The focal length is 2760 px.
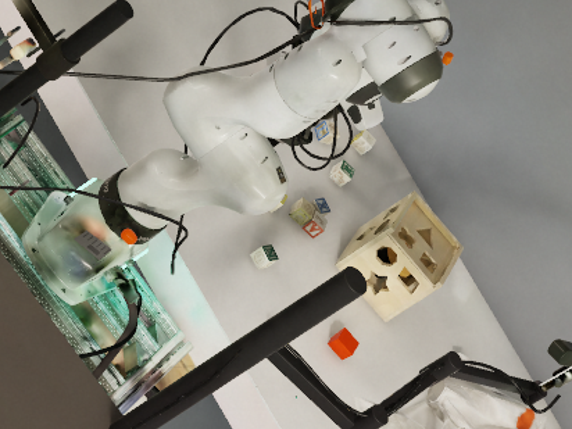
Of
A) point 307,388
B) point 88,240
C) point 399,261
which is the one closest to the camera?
point 307,388

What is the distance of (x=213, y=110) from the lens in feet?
13.890

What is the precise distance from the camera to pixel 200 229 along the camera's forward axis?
4.674 m

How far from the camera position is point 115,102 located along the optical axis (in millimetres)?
4682

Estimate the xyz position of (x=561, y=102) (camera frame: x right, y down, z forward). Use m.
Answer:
(0.500, -0.204, 5.024)

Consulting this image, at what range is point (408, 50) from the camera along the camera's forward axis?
4108 mm

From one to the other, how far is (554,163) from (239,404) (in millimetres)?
840

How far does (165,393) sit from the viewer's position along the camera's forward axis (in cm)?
416.8

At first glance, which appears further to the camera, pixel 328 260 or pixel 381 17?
pixel 328 260

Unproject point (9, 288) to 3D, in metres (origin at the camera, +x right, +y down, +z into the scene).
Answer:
(-0.426, 0.113, 4.235)

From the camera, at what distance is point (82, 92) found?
182.61 inches

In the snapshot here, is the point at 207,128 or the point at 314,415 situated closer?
the point at 207,128

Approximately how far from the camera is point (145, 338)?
177.66 inches

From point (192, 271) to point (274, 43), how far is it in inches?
26.49

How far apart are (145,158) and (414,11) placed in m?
0.514

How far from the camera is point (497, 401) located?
493.0 centimetres

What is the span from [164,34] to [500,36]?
634mm
